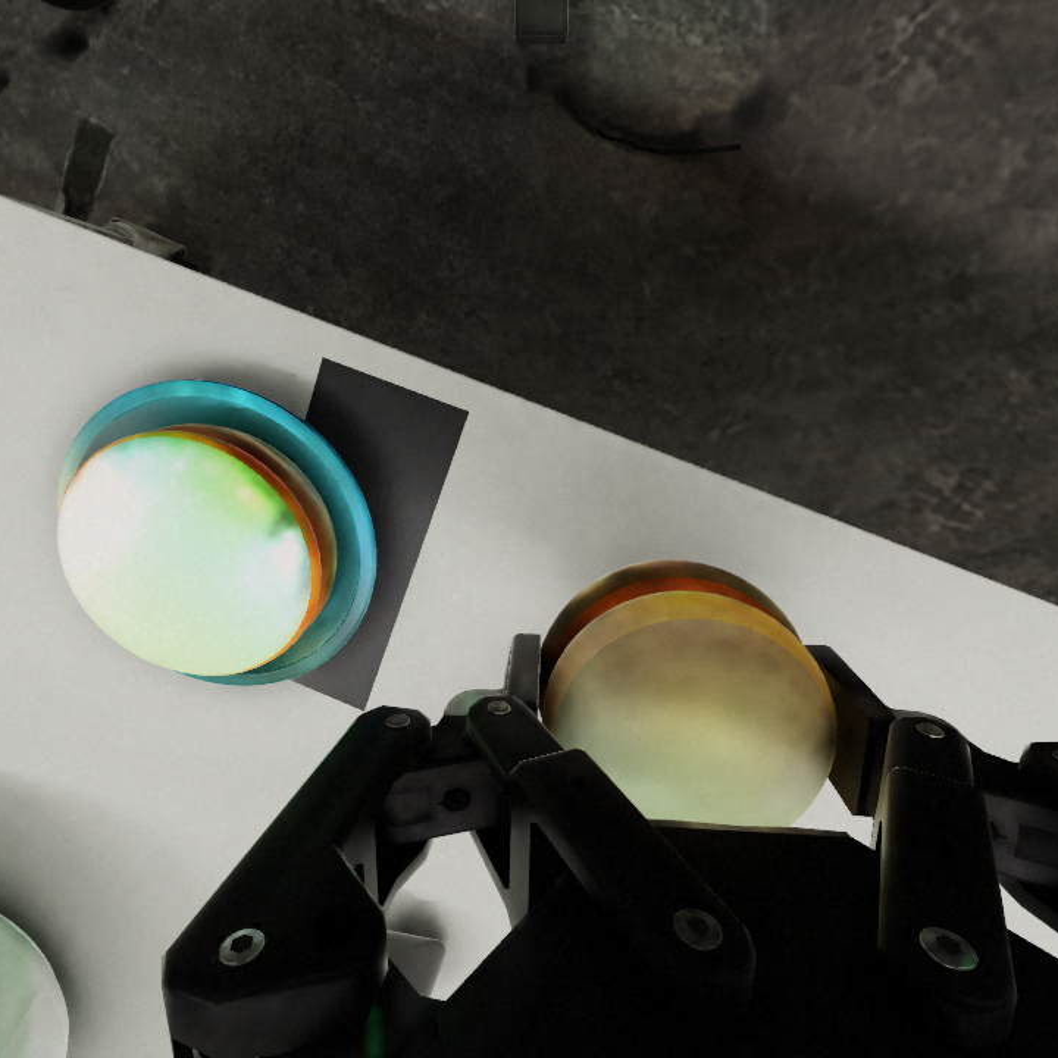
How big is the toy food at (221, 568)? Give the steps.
Real size ≈ 7.2 cm
Edge pixels: (65, 490), (312, 614)
Size in pixels = √((312 - 65)² + (614 - 490)²) = 276 px
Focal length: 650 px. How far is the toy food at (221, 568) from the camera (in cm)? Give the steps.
Distance from the camera = focal length × real size / size in pixels = 650 × 7.2 / 276 = 17.0 cm
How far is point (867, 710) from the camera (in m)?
0.127
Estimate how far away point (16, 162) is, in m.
0.924
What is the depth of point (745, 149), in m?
0.871
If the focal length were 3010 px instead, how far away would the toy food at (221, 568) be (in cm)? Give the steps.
Distance from the camera = focal length × real size / size in pixels = 3010 × 7.2 / 276 = 78.5 cm
